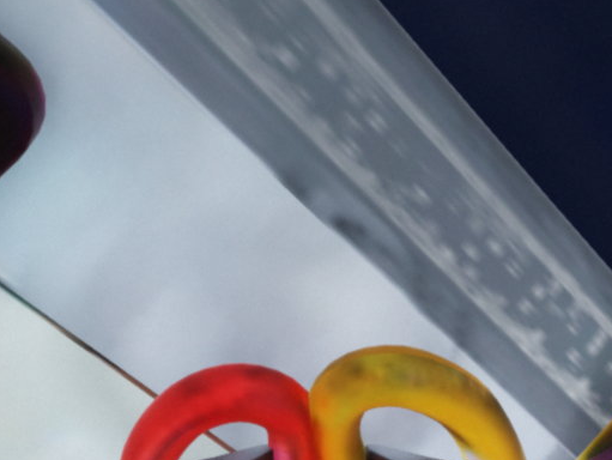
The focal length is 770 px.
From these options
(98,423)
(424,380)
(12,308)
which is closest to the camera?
(424,380)

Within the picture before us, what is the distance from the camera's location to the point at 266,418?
0.604 feet

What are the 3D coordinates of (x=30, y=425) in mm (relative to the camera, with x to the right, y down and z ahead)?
(-85, 61, 242)

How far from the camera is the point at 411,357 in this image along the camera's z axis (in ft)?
0.59

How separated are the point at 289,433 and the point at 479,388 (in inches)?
1.85

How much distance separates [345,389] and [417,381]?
17 mm

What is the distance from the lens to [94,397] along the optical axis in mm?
235

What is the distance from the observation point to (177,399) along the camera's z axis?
0.19 metres

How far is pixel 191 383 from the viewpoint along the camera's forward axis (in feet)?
0.61

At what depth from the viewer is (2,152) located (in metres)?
0.17

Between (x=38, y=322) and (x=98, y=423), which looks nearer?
(x=38, y=322)

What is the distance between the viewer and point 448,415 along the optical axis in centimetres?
18.2

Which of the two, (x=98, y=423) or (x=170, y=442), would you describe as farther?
(x=98, y=423)

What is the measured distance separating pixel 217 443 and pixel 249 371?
0.231 ft

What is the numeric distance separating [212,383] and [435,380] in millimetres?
52

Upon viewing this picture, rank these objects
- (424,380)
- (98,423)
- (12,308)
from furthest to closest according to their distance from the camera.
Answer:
(98,423) > (12,308) > (424,380)

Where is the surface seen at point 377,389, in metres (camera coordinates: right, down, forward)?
(0.017, 0.037, 0.179)

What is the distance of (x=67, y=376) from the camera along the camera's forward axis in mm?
231

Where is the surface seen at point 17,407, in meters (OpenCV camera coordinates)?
(-0.088, 0.054, 0.238)

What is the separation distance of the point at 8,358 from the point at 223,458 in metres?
0.09

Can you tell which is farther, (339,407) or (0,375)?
(0,375)

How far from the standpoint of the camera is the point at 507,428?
0.626ft
